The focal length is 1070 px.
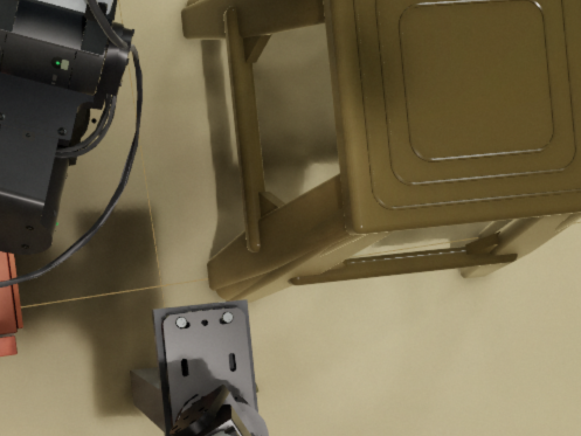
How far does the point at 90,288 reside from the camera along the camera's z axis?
128.6 centimetres

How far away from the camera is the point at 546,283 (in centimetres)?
144.2

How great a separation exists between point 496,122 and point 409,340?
452 millimetres

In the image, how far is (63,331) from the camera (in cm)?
127.4

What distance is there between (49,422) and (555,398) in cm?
66.2

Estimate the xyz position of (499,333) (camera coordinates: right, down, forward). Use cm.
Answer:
(27.2, 15.2, 142.0)

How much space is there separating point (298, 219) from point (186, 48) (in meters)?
0.355

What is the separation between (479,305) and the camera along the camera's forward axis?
1416 millimetres

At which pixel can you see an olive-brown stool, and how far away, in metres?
[498, 118], 1.010 metres

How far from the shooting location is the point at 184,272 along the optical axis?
4.321ft

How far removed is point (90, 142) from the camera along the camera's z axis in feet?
2.185

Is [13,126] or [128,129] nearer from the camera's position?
[13,126]

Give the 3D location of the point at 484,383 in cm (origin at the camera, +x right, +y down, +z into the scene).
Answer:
(25.2, 21.7, 141.1)

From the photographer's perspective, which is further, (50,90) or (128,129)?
(128,129)

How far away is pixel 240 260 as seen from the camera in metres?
1.223

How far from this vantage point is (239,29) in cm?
117.5

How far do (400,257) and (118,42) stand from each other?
64.8 centimetres
